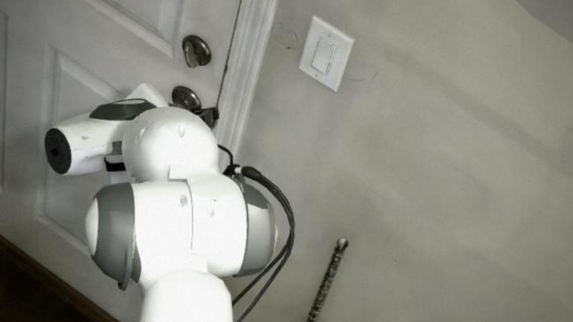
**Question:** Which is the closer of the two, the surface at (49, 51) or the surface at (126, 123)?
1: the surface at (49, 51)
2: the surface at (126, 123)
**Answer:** 2

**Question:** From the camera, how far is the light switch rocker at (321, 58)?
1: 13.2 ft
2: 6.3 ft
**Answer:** 2

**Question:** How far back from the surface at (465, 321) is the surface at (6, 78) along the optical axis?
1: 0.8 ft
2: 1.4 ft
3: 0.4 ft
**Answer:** 2

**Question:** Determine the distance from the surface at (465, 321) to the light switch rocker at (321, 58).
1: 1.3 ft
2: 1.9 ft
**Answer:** 2

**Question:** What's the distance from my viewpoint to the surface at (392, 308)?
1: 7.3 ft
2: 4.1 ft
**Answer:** 1

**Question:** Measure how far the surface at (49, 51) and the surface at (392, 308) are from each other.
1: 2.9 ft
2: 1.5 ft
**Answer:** 1

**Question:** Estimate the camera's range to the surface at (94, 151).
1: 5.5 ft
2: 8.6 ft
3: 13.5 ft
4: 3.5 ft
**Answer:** 1

